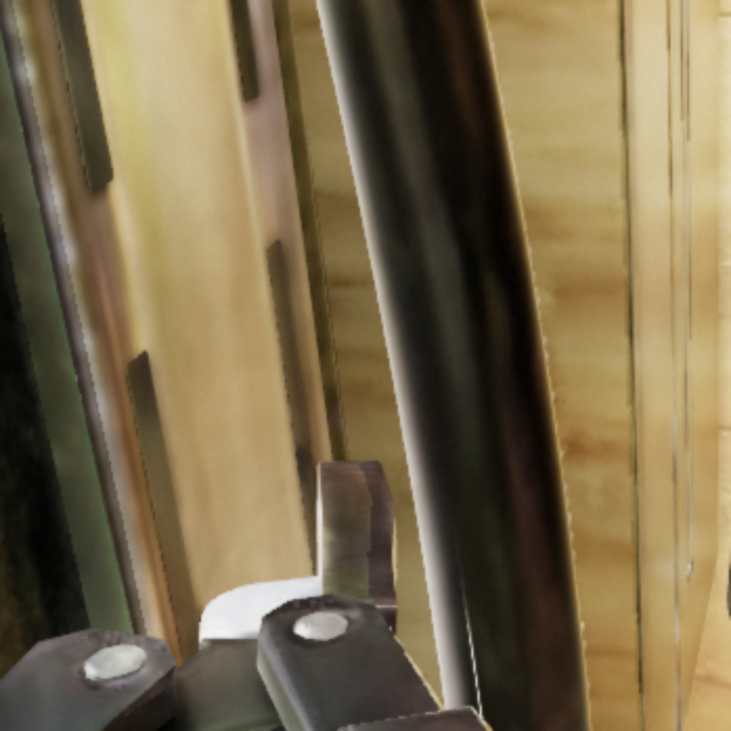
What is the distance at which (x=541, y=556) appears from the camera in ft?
0.764

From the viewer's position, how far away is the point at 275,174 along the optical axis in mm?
269

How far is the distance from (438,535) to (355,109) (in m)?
0.072

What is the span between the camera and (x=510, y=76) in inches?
17.00

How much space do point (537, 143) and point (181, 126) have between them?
0.254 meters

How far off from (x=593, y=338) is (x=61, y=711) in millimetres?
481

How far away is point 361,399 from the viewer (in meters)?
0.316

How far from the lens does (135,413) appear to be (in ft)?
0.722

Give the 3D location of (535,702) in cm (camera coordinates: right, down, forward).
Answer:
(3.0, 6.0, 24.2)

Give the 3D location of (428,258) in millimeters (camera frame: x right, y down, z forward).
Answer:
(10, -16, 213)

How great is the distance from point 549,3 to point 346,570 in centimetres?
37.6

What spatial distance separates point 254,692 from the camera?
0.123 m

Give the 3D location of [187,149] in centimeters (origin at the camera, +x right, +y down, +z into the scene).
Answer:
(-3.0, -3.6, 23.5)

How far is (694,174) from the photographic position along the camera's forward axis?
0.877 m

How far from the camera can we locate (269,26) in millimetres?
265

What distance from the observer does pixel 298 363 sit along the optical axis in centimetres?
28.3
